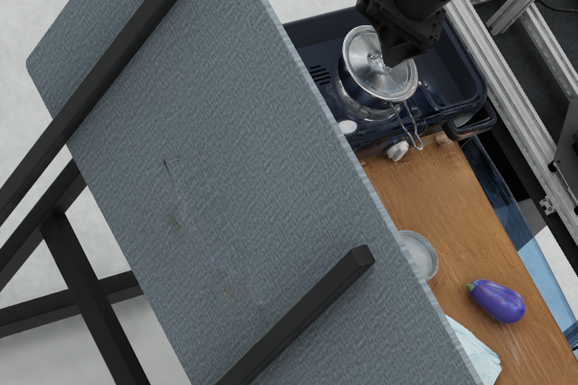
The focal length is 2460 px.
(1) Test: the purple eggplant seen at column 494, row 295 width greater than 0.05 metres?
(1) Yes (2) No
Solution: (2) No
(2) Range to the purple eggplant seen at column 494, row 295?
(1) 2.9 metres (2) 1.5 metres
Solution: (1) 2.9 metres
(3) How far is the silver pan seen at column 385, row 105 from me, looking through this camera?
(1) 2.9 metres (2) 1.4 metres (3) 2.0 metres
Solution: (1) 2.9 metres
